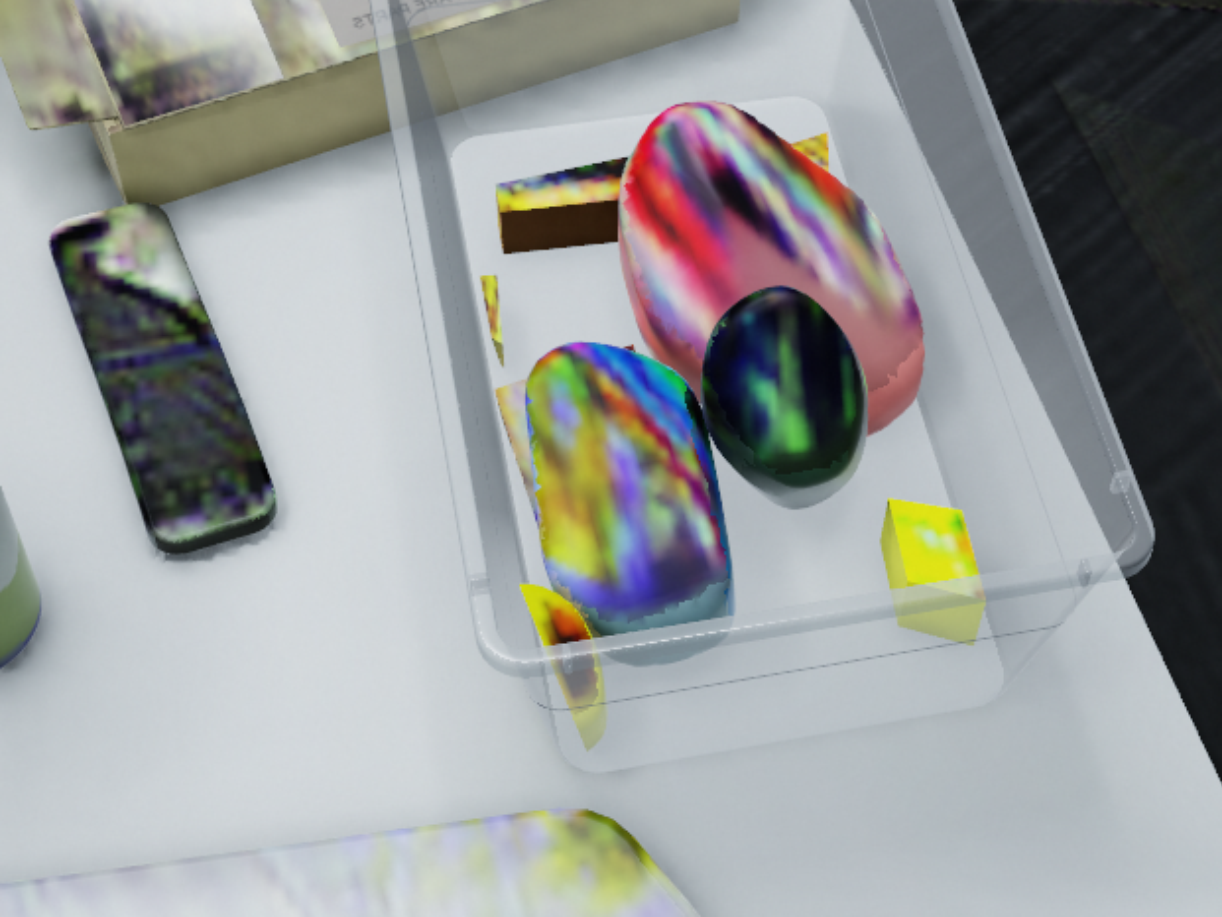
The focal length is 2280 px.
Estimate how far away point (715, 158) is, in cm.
81.0
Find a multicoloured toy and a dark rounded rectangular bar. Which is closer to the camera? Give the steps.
Multicoloured toy: at (622, 550), depth ~ 73.6 cm
Dark rounded rectangular bar: at (136, 256), depth ~ 84.8 cm
Comparison: 73.6 < 84.8
Answer: multicoloured toy
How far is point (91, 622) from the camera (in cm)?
76.4
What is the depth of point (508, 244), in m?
0.86
